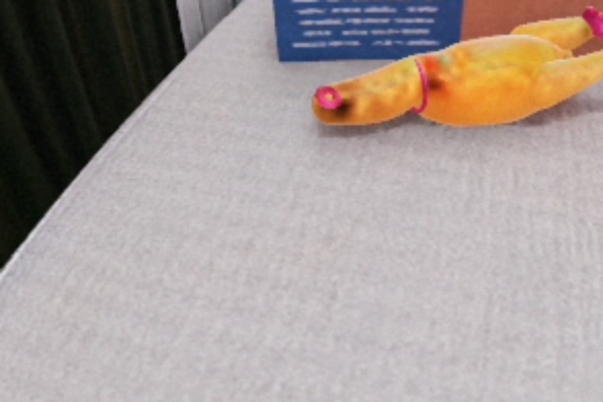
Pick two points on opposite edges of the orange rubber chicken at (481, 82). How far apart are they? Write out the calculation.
True size ≈ 3.6 cm
Edges: (470, 41), (493, 124)
Apparent size = √((493 - 470)² + (124 - 41)²) = 86 px
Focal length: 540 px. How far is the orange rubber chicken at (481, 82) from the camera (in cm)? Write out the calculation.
Depth = focal length × true size / apparent size = 540 × 3.6 / 86 = 22.6 cm
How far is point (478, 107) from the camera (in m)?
0.22
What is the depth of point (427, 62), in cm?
21.7
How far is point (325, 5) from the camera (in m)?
0.25
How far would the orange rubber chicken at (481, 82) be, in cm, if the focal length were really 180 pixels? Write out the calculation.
Depth = focal length × true size / apparent size = 180 × 3.6 / 86 = 7.5 cm
